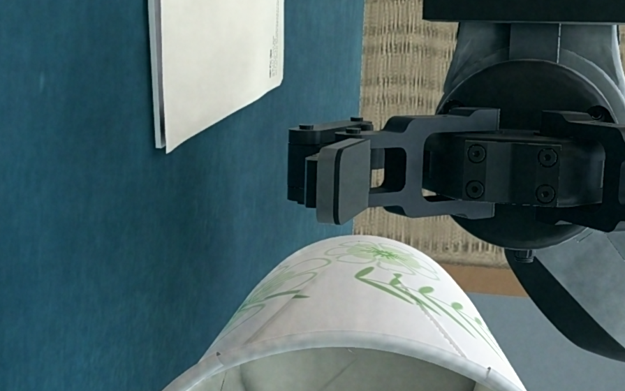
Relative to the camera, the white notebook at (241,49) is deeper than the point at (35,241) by 19.5cm.
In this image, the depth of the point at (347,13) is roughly 89.7cm.
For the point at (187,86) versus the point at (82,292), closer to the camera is the point at (82,292).
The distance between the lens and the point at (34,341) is 40.5cm.
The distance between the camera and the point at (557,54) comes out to 38.4cm.
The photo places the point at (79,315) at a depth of 44.1cm.
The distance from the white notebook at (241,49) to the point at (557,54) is 25.9cm.
